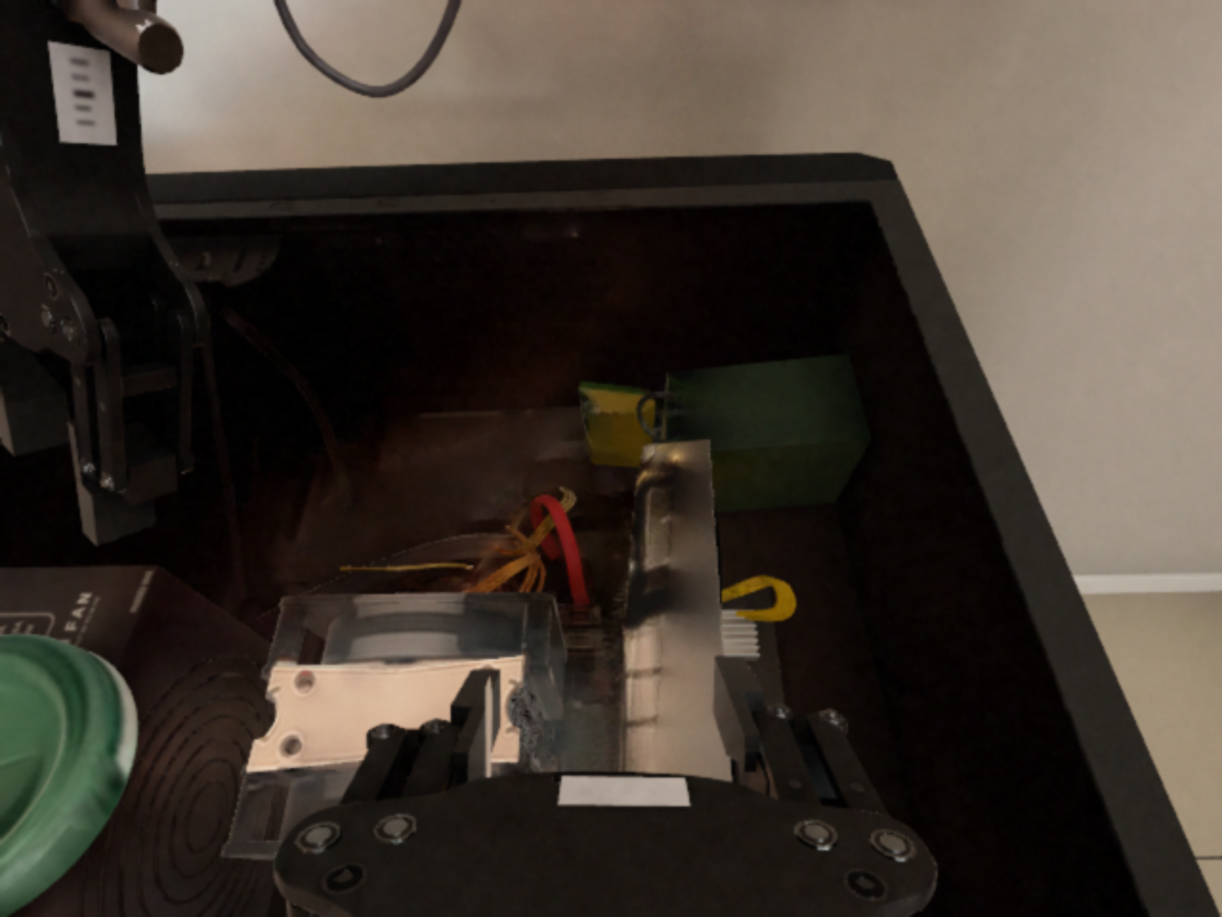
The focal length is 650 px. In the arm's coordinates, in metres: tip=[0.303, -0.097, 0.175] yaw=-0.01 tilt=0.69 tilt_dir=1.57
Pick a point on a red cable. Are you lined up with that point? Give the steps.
Red cable: at (575, 572)
Where the gripper would land if lowered vertically: (611, 787)
Offset right in the image: about -0.018 m
Offset up in the image: about 0.092 m
Image right, in the arm's axes = (cos(yaw), sin(yaw)) = (cos(-0.01), sin(-0.01)) = (1.000, -0.010)
Image up, in the arm's axes = (-sin(yaw), cos(yaw)) = (0.010, 1.000)
Move = offset right * image right + offset up * image up = -0.018 * (1.000, -0.010) + 0.092 * (0.010, 1.000) = (-0.017, 0.092) m
Target = tip + move = (0.303, -0.097) + (-0.017, 0.092) = (0.286, -0.005) m
Distance to move = sqrt((-0.017)^2 + 0.092^2) = 0.094 m
Lined up (within 0.02 m)? 0.094 >= 0.02, so no
